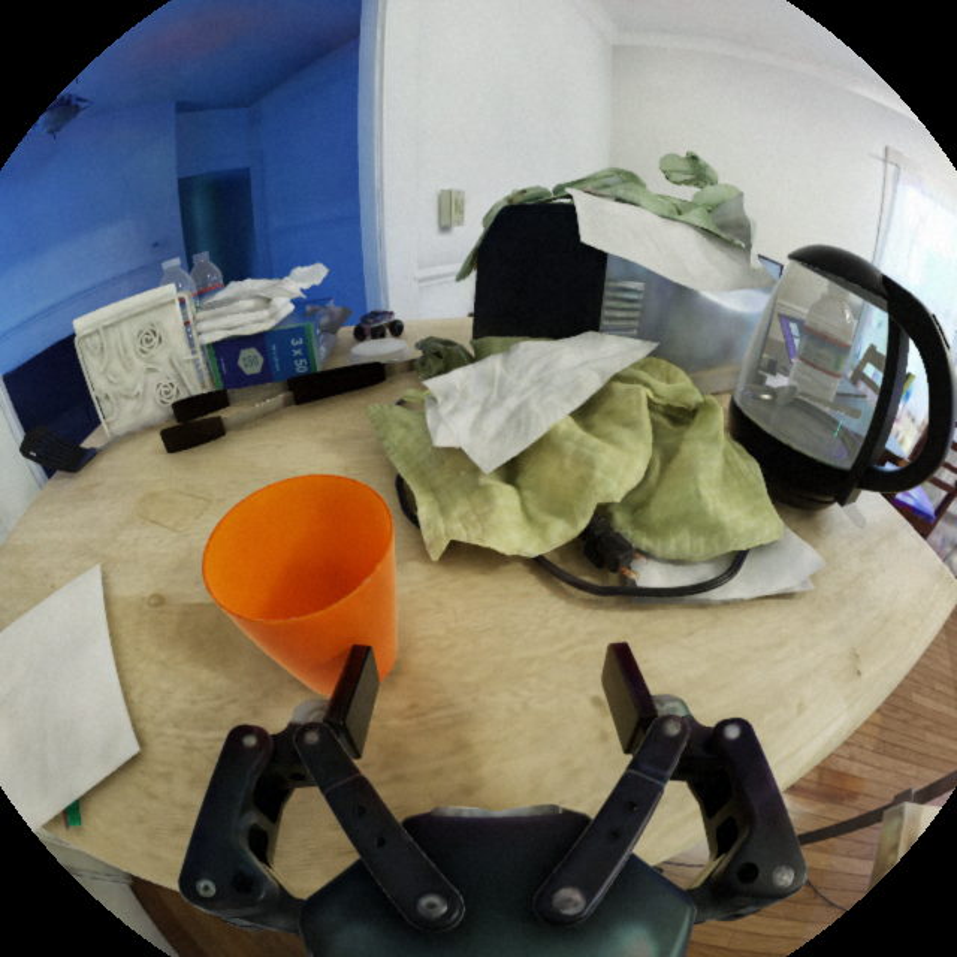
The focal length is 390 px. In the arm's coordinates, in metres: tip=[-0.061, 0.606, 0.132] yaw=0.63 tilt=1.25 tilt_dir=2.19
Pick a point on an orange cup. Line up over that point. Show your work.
Orange cup: pixel (277, 548)
Spot straight below the gripper: (486, 685)
Gap right in the picture ≈ -0.098 m
Gap up in the picture ≈ 0.037 m
Picture right, in the arm's axes = (cos(yaw), sin(yaw)) = (cos(0.63), sin(0.63)) = (0.808, 0.589)
Picture up, in the arm's axes = (-sin(yaw), cos(yaw)) = (-0.589, 0.808)
Move = gap right * picture right + gap up * picture up = -0.098 * (0.808, 0.589) + 0.037 * (-0.589, 0.808) = (-0.101, -0.028) m
New position = tip + move = (-0.061, 0.606) + (-0.101, -0.028) = (-0.162, 0.578) m
Distance to move = sqrt((-0.101)^2 + (-0.028)^2) = 0.105 m
Lined up to begin with (within 0.02 m)? 0.105 >= 0.02, so no
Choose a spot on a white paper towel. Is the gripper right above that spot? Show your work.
White paper towel: pixel (714, 263)
Spot straight below the gripper: (486, 685)
Gap right in the picture ≈ 0.188 m
Gap up in the picture ≈ 0.227 m
Picture right, in the arm's axes = (cos(yaw), sin(yaw)) = (cos(0.63), sin(0.63)) = (0.808, 0.589)
Picture up, in the arm's axes = (-sin(yaw), cos(yaw)) = (-0.589, 0.808)
Move = gap right * picture right + gap up * picture up = 0.188 * (0.808, 0.589) + 0.227 * (-0.589, 0.808) = (0.018, 0.294) m
New position = tip + move = (-0.061, 0.606) + (0.018, 0.294) = (-0.043, 0.900) m
Distance to move = sqrt(0.018^2 + 0.294^2) = 0.295 m
Lined up (within 0.02 m)? 0.295 >= 0.02, so no
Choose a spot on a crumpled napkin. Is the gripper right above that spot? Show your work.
Crumpled napkin: pixel (510, 398)
Spot straight below the gripper: (486, 685)
Gap right in the picture ≈ 0.017 m
Gap up in the picture ≈ 0.156 m
Picture right, in the arm's axes = (cos(yaw), sin(yaw)) = (cos(0.63), sin(0.63)) = (0.808, 0.589)
Picture up, in the arm's axes = (-sin(yaw), cos(yaw)) = (-0.589, 0.808)
Move = gap right * picture right + gap up * picture up = 0.017 * (0.808, 0.589) + 0.156 * (-0.589, 0.808) = (-0.078, 0.136) m
New position = tip + move = (-0.061, 0.606) + (-0.078, 0.136) = (-0.139, 0.742) m
Distance to move = sqrt((-0.078)^2 + 0.136^2) = 0.157 m
Lined up (within 0.02 m)? 0.157 >= 0.02, so no
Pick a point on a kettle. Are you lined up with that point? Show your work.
Kettle: pixel (832, 417)
Spot straight below the gripper: (486, 685)
Gap right in the picture ≈ 0.262 m
Gap up in the picture ≈ 0.117 m
Picture right, in the arm's axes = (cos(yaw), sin(yaw)) = (cos(0.63), sin(0.63)) = (0.808, 0.589)
Picture up, in the arm's axes = (-sin(yaw), cos(yaw)) = (-0.589, 0.808)
Move = gap right * picture right + gap up * picture up = 0.262 * (0.808, 0.589) + 0.117 * (-0.589, 0.808) = (0.143, 0.249) m
New position = tip + move = (-0.061, 0.606) + (0.143, 0.249) = (0.082, 0.855) m
Distance to move = sqrt(0.143^2 + 0.249^2) = 0.287 m
Lined up (within 0.02 m)? 0.287 >= 0.02, so no
